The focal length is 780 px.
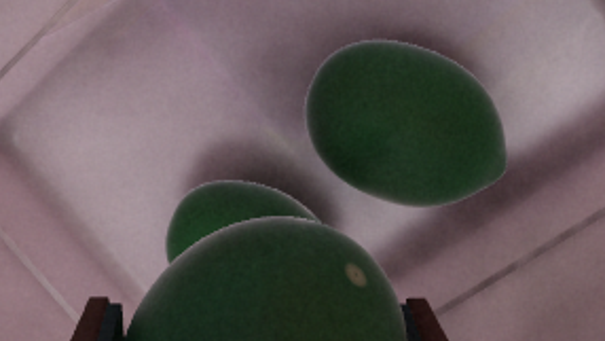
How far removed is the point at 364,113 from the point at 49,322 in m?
0.15

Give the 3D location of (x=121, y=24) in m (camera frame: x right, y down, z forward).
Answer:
(-0.076, -0.061, 0.318)

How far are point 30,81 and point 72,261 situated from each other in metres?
0.08

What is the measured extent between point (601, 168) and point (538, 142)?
27 millimetres

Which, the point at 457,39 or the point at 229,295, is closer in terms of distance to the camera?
the point at 229,295

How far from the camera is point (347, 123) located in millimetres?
260

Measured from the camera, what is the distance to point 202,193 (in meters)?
0.29

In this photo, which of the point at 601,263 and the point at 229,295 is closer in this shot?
the point at 229,295

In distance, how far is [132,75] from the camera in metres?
0.33

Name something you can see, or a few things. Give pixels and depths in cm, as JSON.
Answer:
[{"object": "green lime", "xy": [273, 329], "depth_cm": 13.6}]

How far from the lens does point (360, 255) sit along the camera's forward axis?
153mm

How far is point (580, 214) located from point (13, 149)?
0.778 feet

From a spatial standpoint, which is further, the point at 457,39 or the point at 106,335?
the point at 457,39

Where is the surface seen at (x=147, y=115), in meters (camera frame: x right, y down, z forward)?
(-0.067, -0.024, 0.330)

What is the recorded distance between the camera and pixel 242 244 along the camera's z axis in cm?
14.8

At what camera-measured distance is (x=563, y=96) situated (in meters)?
0.30

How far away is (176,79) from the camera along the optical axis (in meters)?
0.32

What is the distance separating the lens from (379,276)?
153mm
